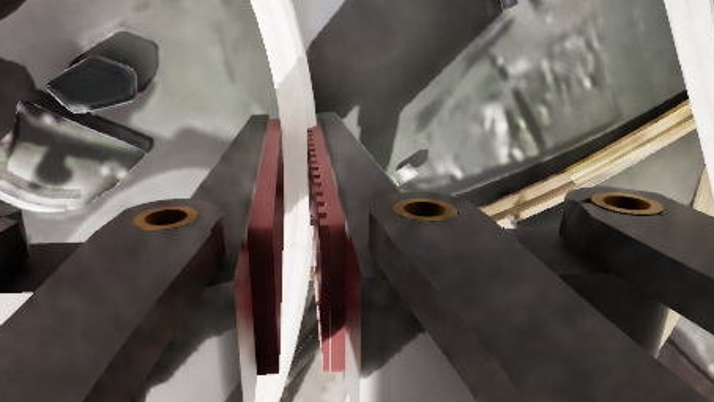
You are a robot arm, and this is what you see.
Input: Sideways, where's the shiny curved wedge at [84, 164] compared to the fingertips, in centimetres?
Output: 5.8 left
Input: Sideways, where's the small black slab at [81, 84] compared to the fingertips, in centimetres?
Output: 5.5 left
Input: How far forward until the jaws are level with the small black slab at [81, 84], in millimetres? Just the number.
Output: 11
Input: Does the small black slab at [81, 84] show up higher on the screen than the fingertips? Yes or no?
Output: Yes.
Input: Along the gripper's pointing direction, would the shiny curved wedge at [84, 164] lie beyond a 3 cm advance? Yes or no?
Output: No.
